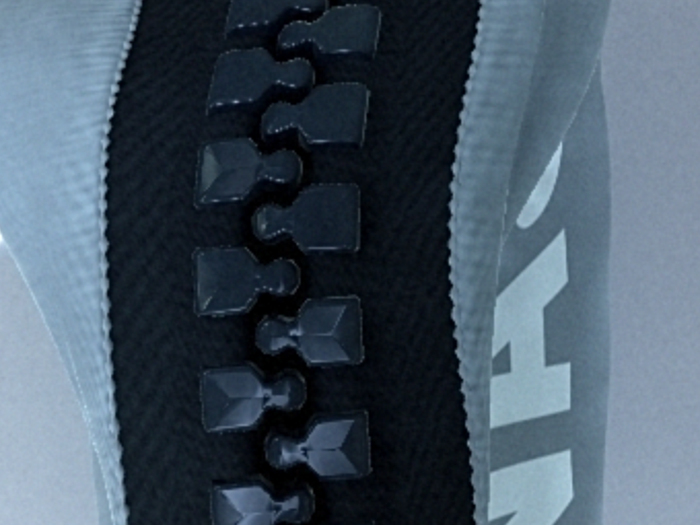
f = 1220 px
The range from the camera to pixel x=423, y=375 is 4.1 inches.
The range from the camera to pixel x=400, y=75 is 4.3 inches.
The range from the camera to the grey pencil case at x=313, y=392 is 4.1 inches.
The range from the camera to pixel x=208, y=235 is 4.1 inches.
The range from the camera to pixel x=515, y=443 is 6.7 inches.
